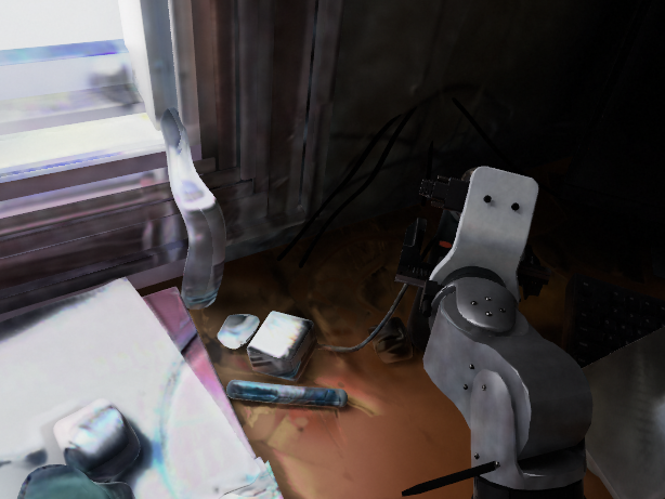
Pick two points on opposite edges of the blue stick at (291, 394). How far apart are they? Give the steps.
True size ≈ 10.8 cm
Edge pixels: (226, 389), (347, 399)
Size in the image = √((347 − 226)² + (399 − 389)²) = 121 px
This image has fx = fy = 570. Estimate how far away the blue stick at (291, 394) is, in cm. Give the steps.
Distance from the camera = focal length × true size / size in the image = 570 × 10.8 / 121 = 50.9 cm
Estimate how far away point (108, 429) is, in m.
0.423
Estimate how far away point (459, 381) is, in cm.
32.3
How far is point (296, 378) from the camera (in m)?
0.532
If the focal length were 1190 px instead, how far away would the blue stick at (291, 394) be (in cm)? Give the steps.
Distance from the camera = focal length × true size / size in the image = 1190 × 10.8 / 121 = 106.2 cm
